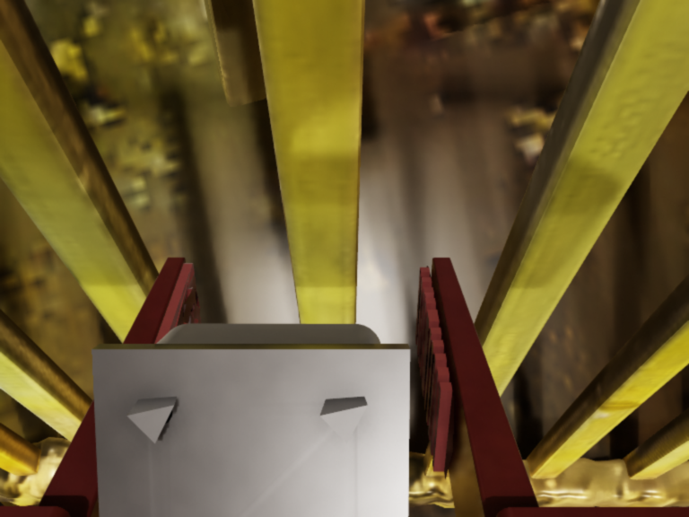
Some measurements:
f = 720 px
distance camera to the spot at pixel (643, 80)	5 in
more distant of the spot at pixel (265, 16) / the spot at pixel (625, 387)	the spot at pixel (625, 387)
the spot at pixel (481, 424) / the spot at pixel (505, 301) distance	3 in
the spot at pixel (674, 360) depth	10 in
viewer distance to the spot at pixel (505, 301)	8 in
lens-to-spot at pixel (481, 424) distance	5 in
